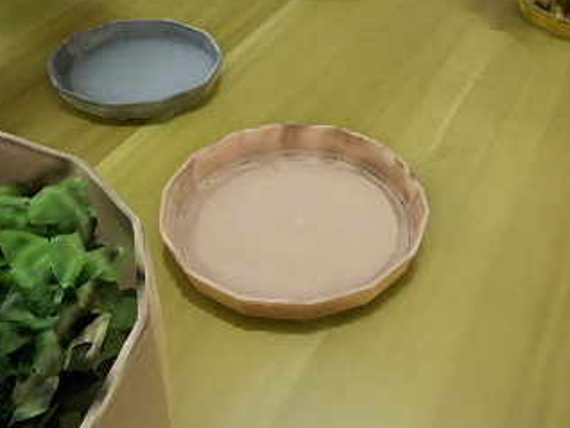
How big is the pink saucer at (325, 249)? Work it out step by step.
True size ≈ 13.8 cm
Edges: (159, 210), (422, 231)
Size in pixels = sqrt((422 - 159)^2 + (231 - 210)^2) = 264 px
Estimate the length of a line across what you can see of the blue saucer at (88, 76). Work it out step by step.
True size ≈ 11.0 cm
Edges: (48, 68), (220, 68)
Size in pixels = 220 - 48 = 172 px
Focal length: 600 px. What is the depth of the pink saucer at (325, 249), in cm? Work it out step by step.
Distance = focal length * true size / size in pixels = 600 * 13.8 / 264 = 31.4 cm
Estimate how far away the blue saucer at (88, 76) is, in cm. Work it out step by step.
Distance = focal length * true size / size in pixels = 600 * 11.0 / 172 = 38.4 cm
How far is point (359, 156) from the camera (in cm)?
36.3
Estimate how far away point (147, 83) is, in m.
0.407
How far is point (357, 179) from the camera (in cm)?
35.7
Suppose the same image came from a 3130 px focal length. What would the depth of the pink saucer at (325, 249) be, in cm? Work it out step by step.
Distance = focal length * true size / size in pixels = 3130 * 13.8 / 264 = 163.6 cm
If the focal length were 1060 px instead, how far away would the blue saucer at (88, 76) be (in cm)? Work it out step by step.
Distance = focal length * true size / size in pixels = 1060 * 11.0 / 172 = 67.8 cm
